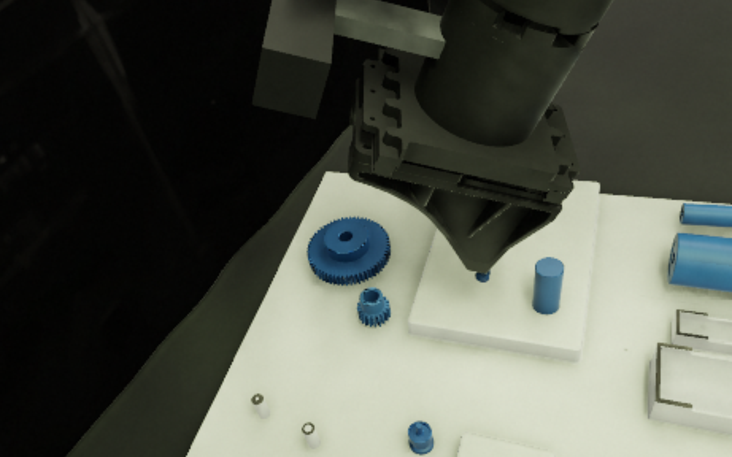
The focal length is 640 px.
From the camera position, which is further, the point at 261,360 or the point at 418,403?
the point at 261,360

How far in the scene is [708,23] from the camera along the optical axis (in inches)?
25.24

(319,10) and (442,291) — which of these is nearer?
(319,10)

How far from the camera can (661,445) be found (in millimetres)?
355

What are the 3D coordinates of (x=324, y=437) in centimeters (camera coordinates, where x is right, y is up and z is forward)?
(-2.5, -12.7, 38.2)

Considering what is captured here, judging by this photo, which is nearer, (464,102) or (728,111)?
(464,102)

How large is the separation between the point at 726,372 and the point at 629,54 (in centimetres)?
35.1

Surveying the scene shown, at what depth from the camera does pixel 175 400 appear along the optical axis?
0.417 m

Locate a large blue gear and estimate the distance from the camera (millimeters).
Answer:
(337, 248), 464 millimeters

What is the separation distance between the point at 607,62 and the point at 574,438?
0.387 metres

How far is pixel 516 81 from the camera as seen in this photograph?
258mm

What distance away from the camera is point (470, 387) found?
394 millimetres

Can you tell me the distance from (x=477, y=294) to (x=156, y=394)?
22.6 cm

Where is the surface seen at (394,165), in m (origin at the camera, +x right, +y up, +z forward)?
(0.011, 0.026, 0.269)

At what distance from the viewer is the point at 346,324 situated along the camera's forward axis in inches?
17.32

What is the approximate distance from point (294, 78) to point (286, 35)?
1.6 centimetres

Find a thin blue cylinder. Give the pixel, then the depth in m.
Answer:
[712,218], 0.449 m

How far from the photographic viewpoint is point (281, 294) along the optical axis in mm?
467

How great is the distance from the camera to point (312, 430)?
0.365 m
